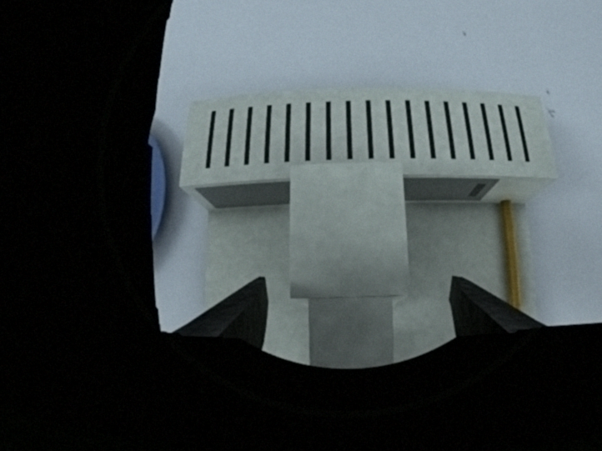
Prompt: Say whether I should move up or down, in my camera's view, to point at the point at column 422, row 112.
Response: I'd say up.

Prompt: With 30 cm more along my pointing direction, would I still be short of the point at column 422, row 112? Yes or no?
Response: No.

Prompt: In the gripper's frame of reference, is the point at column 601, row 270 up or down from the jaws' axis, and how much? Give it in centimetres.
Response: Shift 7.5 cm down.

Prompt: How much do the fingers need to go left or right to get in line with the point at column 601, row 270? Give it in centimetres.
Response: Roughly 22.3 cm right.

